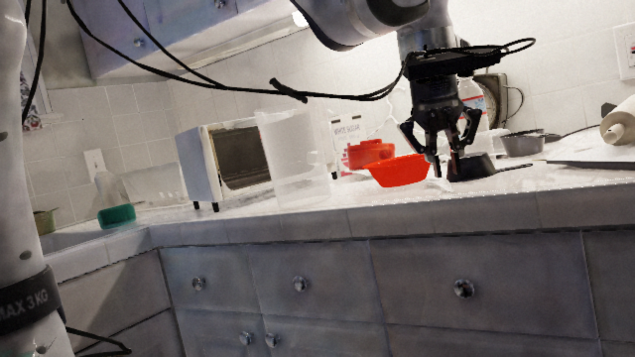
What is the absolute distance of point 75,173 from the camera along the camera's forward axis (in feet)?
5.86

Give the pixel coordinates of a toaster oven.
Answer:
[219,166]

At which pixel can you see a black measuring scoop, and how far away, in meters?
(478, 168), 0.923 meters

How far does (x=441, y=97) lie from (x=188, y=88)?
4.635ft

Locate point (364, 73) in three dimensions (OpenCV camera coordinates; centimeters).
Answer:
(13.8, -30.7, 155.6)

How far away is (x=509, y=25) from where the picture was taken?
1285 millimetres

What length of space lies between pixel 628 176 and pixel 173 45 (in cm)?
130.3

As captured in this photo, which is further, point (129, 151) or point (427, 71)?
point (129, 151)

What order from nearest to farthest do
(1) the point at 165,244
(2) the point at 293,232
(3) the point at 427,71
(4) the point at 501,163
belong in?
(3) the point at 427,71, (2) the point at 293,232, (4) the point at 501,163, (1) the point at 165,244

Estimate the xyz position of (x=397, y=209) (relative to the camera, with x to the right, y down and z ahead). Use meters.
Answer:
(0.127, 0.050, 0.845)

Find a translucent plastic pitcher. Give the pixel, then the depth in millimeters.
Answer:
(298, 141), 1030 millimeters

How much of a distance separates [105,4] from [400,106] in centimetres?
101.7

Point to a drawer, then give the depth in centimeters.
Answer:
[414,272], 86.1 centimeters

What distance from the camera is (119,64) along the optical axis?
175.1 centimetres

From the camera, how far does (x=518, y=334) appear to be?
782 millimetres

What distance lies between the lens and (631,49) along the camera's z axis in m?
1.14

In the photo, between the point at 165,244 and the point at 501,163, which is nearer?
the point at 501,163

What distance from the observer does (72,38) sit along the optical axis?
1839mm

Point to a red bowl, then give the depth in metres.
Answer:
[387, 168], 1.021 metres

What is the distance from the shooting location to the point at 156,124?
205.1 centimetres

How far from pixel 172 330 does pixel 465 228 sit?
0.84 m

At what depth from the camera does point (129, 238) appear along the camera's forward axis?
1.23 meters
